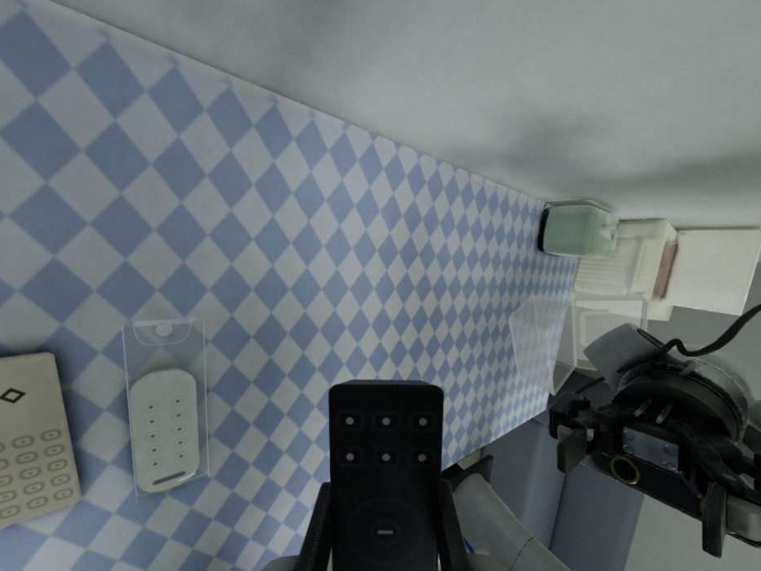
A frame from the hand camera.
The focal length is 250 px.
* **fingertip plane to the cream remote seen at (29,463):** 7.6 cm
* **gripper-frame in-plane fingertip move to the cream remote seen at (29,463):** left by 28.4 cm, down by 5.5 cm
